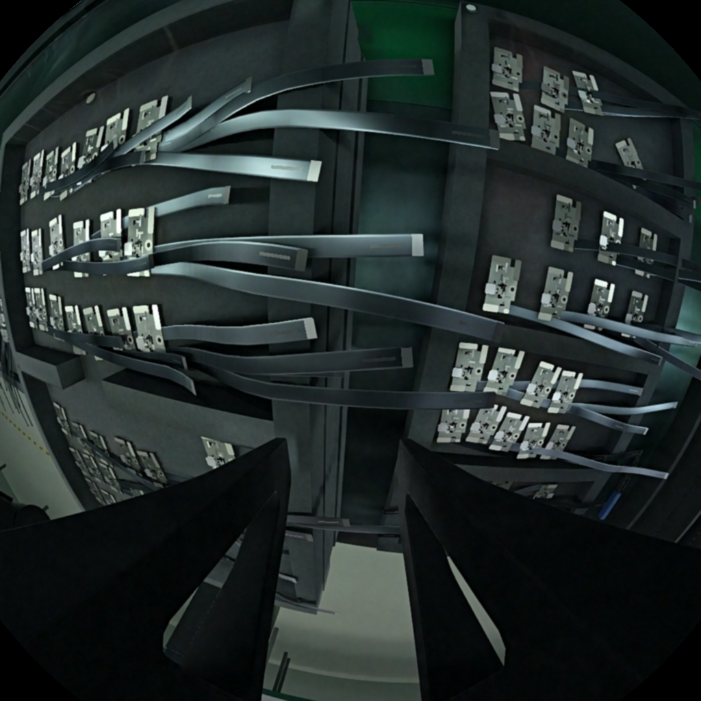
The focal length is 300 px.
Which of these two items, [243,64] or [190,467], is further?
[190,467]

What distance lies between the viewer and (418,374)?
0.214m

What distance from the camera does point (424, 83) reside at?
151mm

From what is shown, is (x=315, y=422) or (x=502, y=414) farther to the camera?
(x=502, y=414)

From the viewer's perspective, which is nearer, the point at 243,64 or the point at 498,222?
the point at 243,64

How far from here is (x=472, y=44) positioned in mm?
112

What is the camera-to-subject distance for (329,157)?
3.94 inches

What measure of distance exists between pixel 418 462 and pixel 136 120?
0.668ft

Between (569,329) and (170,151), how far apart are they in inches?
10.30

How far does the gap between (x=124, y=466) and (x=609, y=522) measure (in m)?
0.566

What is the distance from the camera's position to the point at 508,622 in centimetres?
1.8

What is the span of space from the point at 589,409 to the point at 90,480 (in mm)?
499

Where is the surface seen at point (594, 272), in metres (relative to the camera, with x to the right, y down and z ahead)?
(0.175, -0.056, 0.164)

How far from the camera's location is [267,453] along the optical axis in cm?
5.8

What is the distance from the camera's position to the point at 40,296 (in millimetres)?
153

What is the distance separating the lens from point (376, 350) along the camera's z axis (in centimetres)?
9.7

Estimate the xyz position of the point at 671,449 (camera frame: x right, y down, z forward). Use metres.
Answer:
(0.367, 0.113, 0.195)
